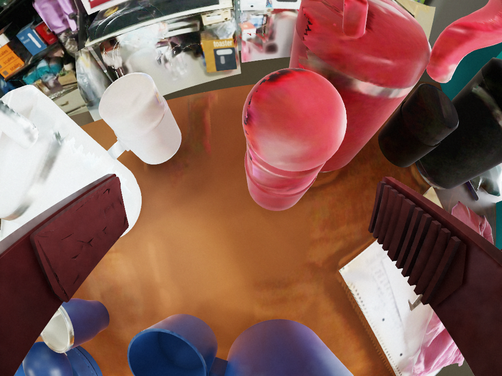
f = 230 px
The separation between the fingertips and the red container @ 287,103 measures 0.072 m.
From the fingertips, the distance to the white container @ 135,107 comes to 0.187 m.
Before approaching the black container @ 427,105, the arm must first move 0.199 m right and 0.051 m up.
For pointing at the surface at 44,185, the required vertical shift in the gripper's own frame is down.
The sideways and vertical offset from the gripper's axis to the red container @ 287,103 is 0.021 m right and 0.034 m up.
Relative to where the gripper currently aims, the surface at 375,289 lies 0.174 m right and 0.195 m down.
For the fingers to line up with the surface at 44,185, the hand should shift 0.165 m left.
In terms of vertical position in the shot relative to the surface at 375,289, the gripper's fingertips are further up.
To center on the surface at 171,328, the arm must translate left.
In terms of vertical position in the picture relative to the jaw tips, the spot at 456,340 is further down.
